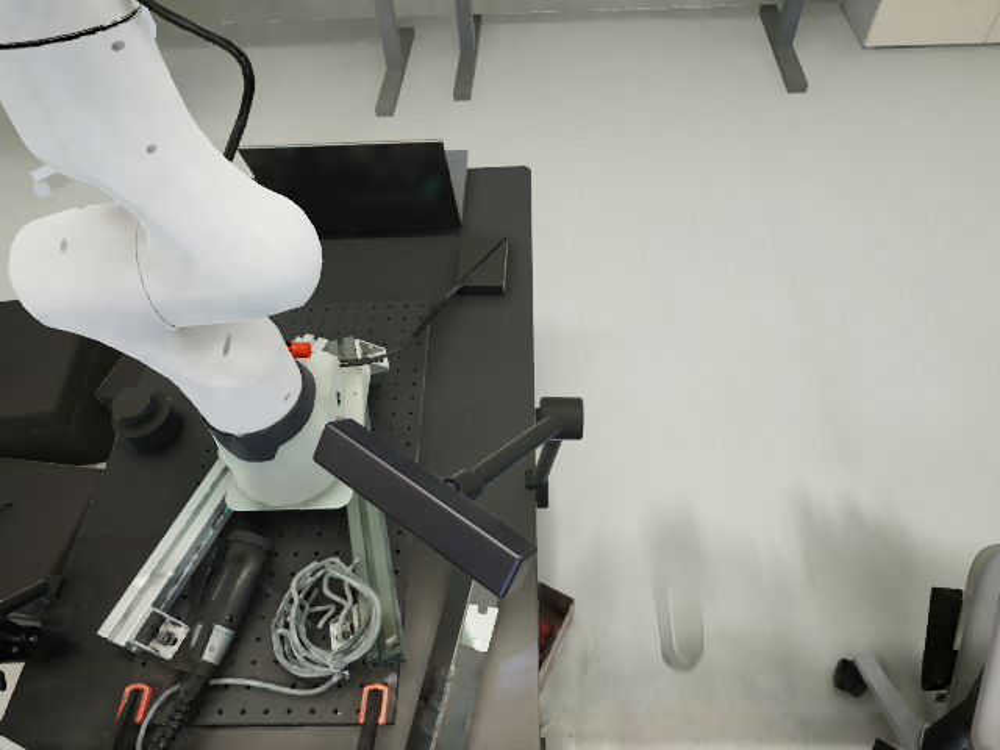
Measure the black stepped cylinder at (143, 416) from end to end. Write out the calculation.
True size ≈ 9.7 cm
Opposite edges: (120, 393), (171, 445)
Size in the image = √((171 - 120)² + (445 - 393)²) = 73 px
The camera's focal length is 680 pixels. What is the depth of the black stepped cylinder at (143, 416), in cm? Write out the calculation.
Depth = focal length × true size / size in the image = 680 × 9.7 / 73 = 90.4 cm
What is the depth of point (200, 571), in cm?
83.2
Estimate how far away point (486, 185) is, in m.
1.259
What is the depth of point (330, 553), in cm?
83.4
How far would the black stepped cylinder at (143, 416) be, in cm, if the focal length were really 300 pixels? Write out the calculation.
Depth = focal length × true size / size in the image = 300 × 9.7 / 73 = 39.9 cm
